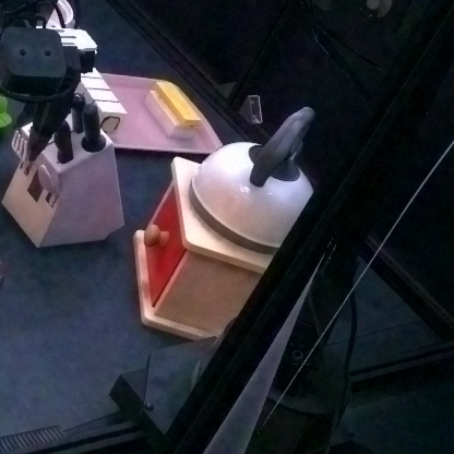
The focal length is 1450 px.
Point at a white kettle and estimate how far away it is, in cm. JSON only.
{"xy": [220, 186], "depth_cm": 138.5}
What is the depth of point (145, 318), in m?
1.42
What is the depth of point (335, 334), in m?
1.55
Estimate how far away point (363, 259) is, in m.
1.70
